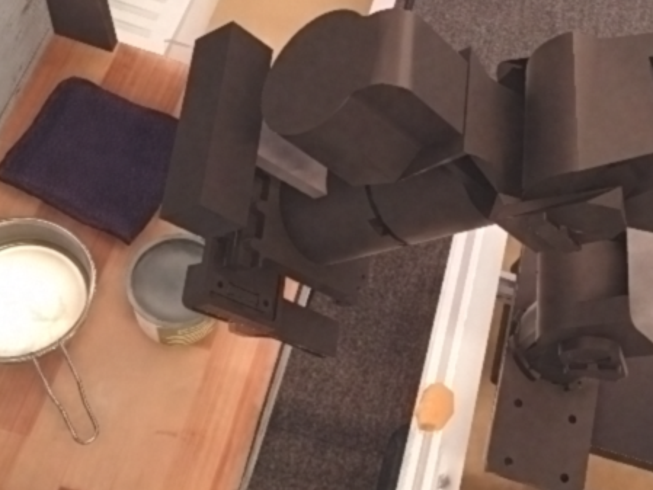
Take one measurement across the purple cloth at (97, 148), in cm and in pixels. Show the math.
Real size ≈ 10.0 cm
Opposite edges: (65, 213), (123, 97)
Size in pixels = √((123 − 65)² + (213 − 97)²) = 130 px
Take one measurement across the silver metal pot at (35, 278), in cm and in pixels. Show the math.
Real size ≈ 8.5 cm
Opposite edges: (5, 364), (90, 255)
Size in pixels = √((90 − 5)² + (364 − 255)²) = 138 px
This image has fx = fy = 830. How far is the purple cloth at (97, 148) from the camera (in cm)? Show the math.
Distance = focal length × real size / size in pixels = 830 × 10.0 / 130 = 63.8 cm
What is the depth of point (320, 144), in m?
0.318
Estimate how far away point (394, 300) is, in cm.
118.4
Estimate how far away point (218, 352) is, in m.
0.576
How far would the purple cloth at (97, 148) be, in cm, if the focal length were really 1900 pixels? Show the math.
Distance = focal length × real size / size in pixels = 1900 × 10.0 / 130 = 146.2 cm
